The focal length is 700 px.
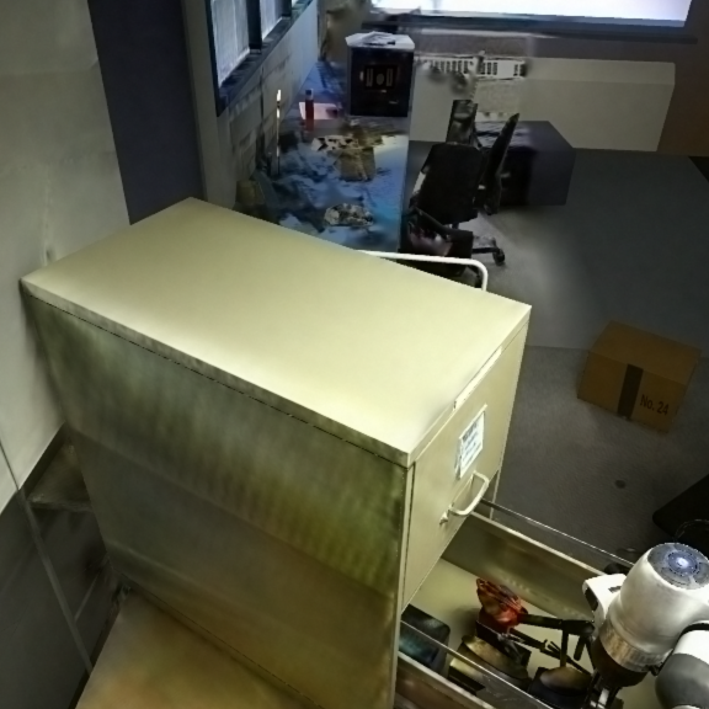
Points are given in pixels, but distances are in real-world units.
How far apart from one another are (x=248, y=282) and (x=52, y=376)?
16.01 inches

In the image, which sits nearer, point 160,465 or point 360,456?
point 360,456

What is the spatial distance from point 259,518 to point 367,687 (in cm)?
35.3

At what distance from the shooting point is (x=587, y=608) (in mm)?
1282

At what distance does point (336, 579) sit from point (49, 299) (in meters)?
0.614

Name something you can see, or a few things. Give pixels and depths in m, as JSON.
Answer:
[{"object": "beige file cabinet", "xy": [275, 436], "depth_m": 0.934}, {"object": "small black tripod", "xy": [569, 627], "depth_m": 1.080}, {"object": "paper note", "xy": [469, 454], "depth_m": 1.011}]

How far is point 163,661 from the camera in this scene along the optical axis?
1.412 meters

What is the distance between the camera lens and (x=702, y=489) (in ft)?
7.821

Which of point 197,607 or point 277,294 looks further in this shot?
point 197,607

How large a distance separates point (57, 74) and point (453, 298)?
0.775 m

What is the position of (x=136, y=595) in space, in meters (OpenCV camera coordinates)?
(-0.477, 0.526, 1.533)

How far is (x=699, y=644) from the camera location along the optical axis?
78.2 cm

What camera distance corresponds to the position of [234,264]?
1.152 meters

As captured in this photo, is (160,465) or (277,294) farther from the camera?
(160,465)

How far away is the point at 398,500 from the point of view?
0.856 metres

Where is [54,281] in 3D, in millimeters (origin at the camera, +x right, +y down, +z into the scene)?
(-471, -115, 1101)

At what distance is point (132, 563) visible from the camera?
1465 millimetres

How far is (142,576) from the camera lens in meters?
1.473
